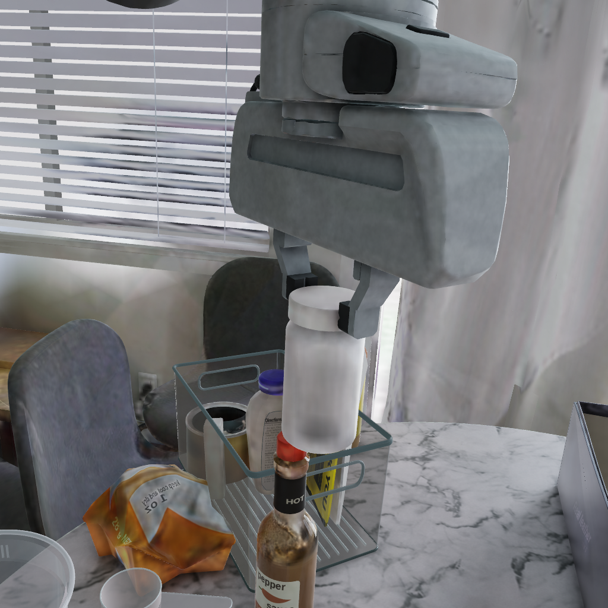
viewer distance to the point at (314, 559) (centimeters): 44.0
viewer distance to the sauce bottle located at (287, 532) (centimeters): 42.5
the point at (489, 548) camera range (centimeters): 56.9
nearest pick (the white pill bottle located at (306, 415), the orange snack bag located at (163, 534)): white pill bottle
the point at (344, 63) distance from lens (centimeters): 23.7
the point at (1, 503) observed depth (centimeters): 100.0
